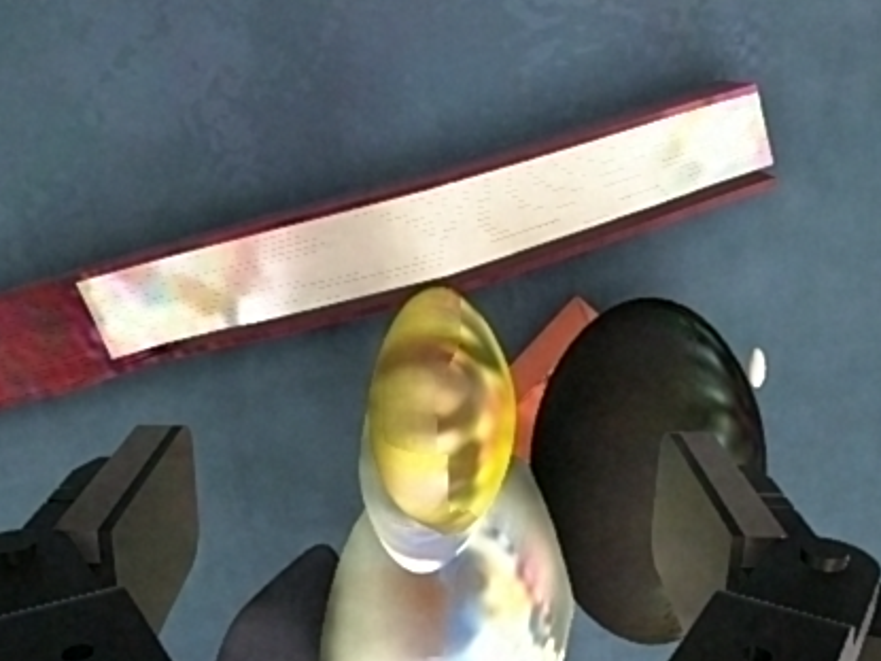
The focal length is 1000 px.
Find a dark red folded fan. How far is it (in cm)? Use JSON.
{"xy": [43, 347], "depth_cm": 29.4}
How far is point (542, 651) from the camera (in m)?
0.206
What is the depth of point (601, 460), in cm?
20.3
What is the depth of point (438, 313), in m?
0.145
